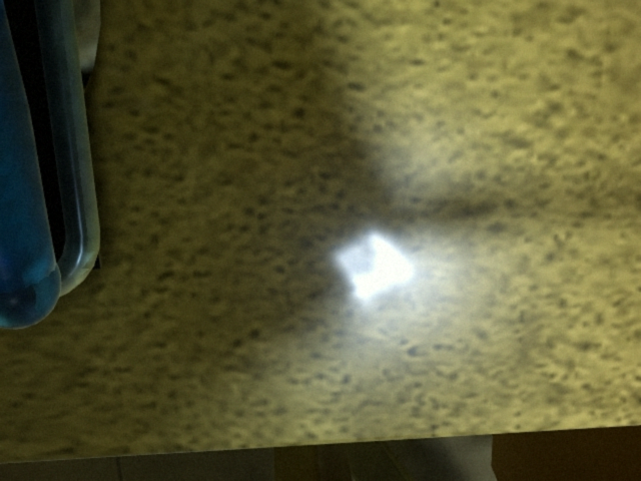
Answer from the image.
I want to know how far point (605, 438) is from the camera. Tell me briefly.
69.9cm from the camera.
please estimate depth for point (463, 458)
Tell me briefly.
That's 128.0cm.
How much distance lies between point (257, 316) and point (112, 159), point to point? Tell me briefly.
The distance is about 6.0cm.
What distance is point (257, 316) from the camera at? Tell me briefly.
22.0cm or so.
